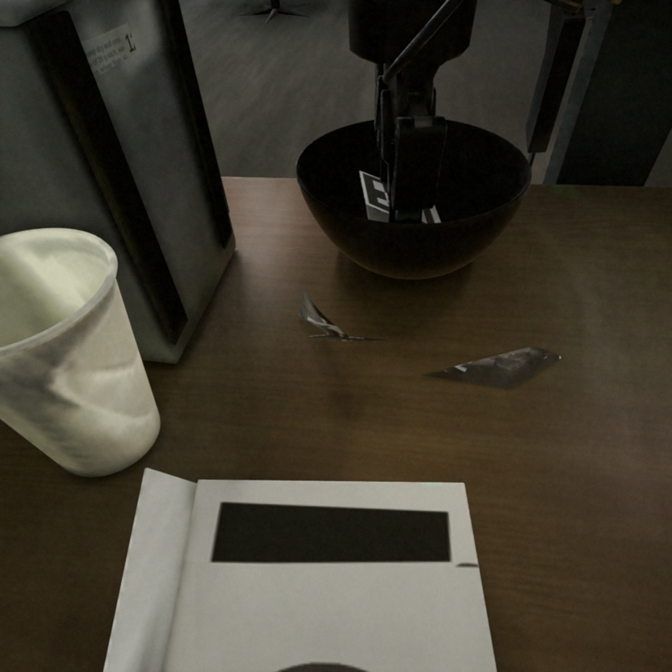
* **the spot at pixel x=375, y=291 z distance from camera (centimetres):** 36.1
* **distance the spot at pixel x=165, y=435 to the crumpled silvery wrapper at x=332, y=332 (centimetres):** 11.8
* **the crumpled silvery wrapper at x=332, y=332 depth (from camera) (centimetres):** 30.2
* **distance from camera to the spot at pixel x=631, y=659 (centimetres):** 19.9
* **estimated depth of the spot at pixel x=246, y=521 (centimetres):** 18.6
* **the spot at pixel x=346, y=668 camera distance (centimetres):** 15.3
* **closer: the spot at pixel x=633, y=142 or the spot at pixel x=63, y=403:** spot at pixel x=63, y=403
